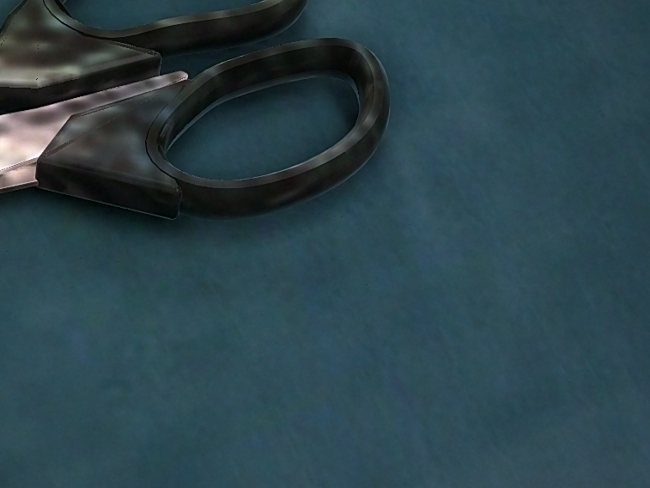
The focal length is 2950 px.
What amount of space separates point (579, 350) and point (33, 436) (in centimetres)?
9.5

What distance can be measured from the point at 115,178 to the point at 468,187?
6.5 cm

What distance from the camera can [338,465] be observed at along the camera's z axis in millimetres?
486

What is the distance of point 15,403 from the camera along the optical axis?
0.48 m

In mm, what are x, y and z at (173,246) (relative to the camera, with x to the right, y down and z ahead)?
(-26, 0, 505)

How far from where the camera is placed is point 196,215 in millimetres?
498

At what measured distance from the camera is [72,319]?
0.49 meters

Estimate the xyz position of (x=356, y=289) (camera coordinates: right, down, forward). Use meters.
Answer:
(0.005, 0.008, 0.505)

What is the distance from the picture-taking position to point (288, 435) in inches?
19.22

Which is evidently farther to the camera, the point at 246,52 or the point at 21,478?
the point at 246,52

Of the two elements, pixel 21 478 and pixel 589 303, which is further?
pixel 589 303

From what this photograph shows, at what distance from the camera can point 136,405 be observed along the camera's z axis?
487 millimetres

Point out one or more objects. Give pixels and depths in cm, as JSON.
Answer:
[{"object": "black handled scissors", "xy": [93, 92], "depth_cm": 51.2}]

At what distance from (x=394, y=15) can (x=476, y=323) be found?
0.07 m

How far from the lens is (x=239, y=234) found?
19.99 inches

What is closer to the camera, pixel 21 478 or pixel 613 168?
pixel 21 478

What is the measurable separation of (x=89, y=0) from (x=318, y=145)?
0.05 m

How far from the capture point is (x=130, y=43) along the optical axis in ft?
1.68
